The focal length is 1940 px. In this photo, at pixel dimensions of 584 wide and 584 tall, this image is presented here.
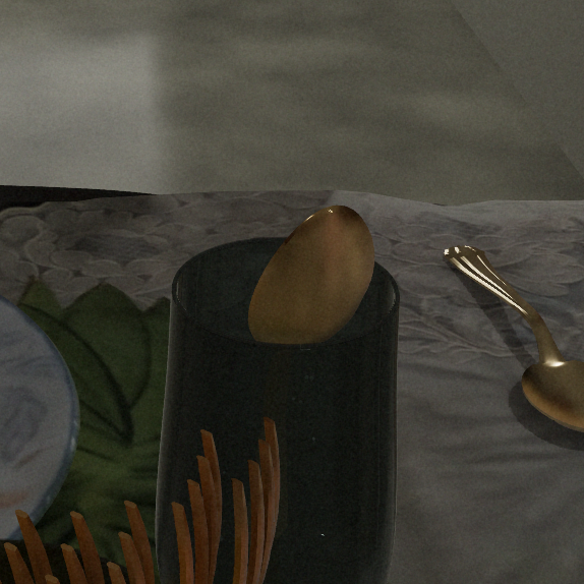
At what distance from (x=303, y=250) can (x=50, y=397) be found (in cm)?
19.9

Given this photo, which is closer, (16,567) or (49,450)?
(16,567)

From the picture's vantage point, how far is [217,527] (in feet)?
0.992

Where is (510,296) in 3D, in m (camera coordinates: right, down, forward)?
(0.082, 0.002, 0.733)

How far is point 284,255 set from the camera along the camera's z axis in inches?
18.43

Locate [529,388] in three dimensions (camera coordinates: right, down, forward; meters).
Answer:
(0.084, 0.034, 0.685)

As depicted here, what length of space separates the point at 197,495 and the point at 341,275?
0.190 metres

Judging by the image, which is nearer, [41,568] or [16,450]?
[41,568]

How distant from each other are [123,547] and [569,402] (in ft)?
1.393

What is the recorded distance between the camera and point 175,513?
28.5 cm

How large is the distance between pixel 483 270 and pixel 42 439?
0.219 m

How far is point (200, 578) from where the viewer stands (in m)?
0.298

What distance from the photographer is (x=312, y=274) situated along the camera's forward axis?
0.471 meters

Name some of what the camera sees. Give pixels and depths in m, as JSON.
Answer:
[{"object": "gold spoon", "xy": [553, 388], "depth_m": 0.692}, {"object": "standing fork", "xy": [209, 533], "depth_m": 0.301}]

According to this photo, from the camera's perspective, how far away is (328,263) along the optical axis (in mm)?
471

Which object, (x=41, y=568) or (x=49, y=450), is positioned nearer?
(x=41, y=568)

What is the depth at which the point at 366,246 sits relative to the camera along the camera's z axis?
18.87 inches

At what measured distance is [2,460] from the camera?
619 mm
